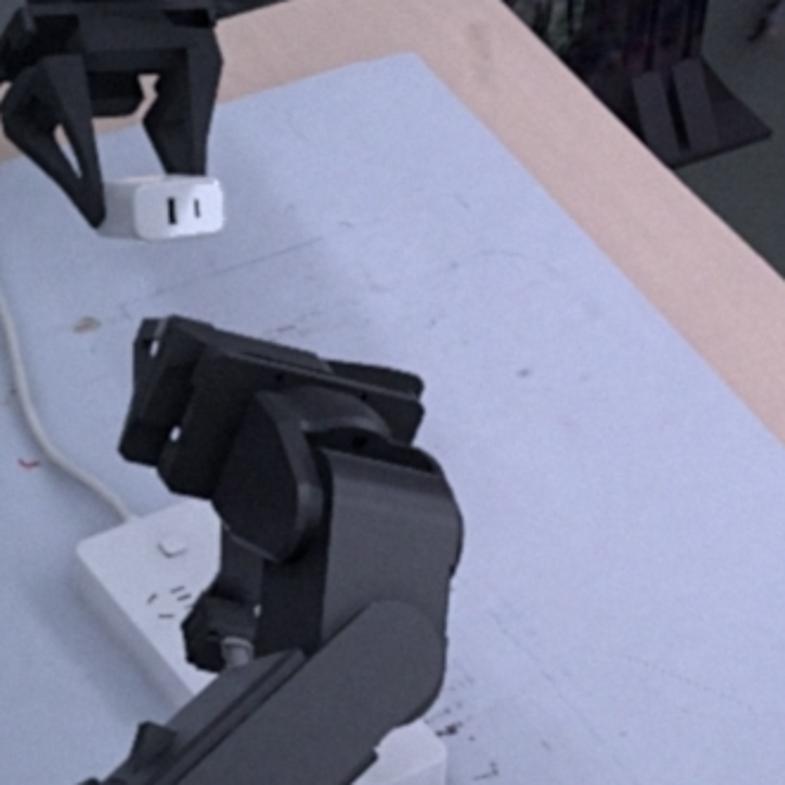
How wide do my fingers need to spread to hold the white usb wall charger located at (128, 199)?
0.03 meters

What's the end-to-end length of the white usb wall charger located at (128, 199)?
0.06 meters

